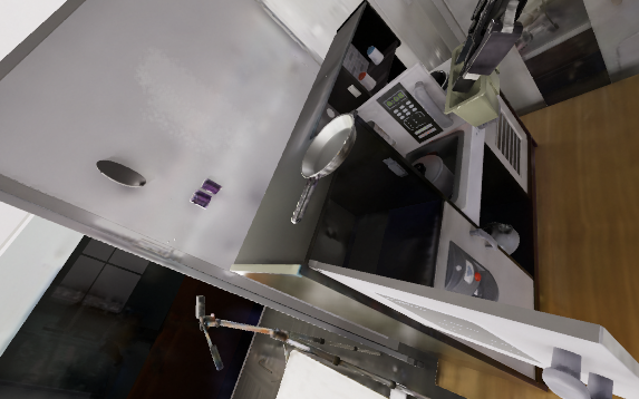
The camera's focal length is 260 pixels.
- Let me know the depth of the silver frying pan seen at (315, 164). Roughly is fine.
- 47 cm
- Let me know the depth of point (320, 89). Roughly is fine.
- 74 cm
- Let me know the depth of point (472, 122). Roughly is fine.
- 38 cm
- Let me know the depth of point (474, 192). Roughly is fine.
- 71 cm
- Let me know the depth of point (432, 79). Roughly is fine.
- 43 cm
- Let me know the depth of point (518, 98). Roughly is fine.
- 132 cm
